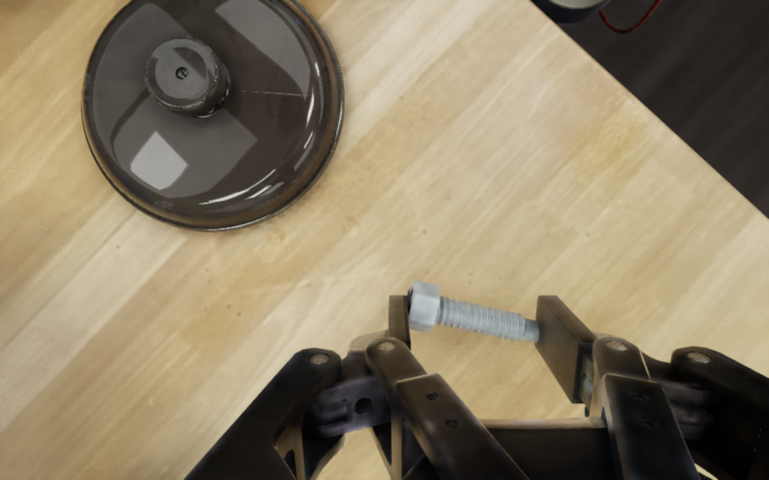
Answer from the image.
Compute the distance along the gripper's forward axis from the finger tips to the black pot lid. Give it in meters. 0.024m
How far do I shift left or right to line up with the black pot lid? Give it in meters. left: 0.115m
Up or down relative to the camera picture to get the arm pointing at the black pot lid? up
